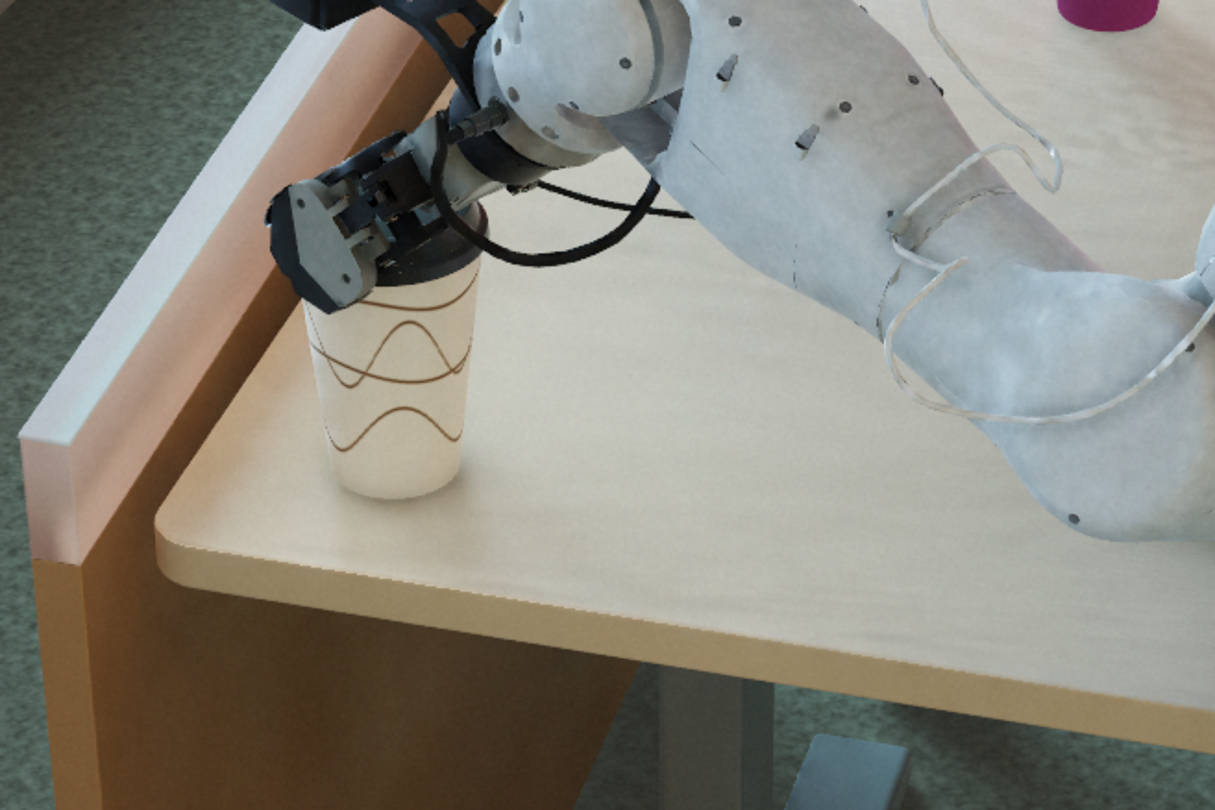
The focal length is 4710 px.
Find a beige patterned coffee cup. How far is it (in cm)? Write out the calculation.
Pixel: (361, 359)
Endpoints: (320, 398), (469, 372)
Size in the image = √((469 - 320)² + (398 - 372)²) = 151 px
True size ≈ 7.2 cm
Distance from the camera = focal length · true size / size in the image = 4710 · 7.2 / 151 = 224.6 cm
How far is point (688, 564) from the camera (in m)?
2.209
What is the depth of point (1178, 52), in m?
2.628
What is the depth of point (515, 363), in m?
2.356
